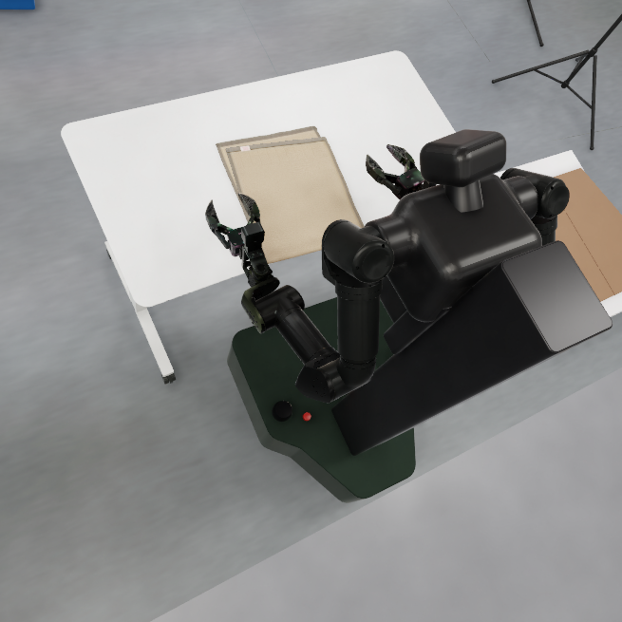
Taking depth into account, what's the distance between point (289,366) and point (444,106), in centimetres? 186
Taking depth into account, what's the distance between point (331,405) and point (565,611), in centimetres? 125
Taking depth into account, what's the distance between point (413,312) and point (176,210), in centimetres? 78
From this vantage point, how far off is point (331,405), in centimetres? 200
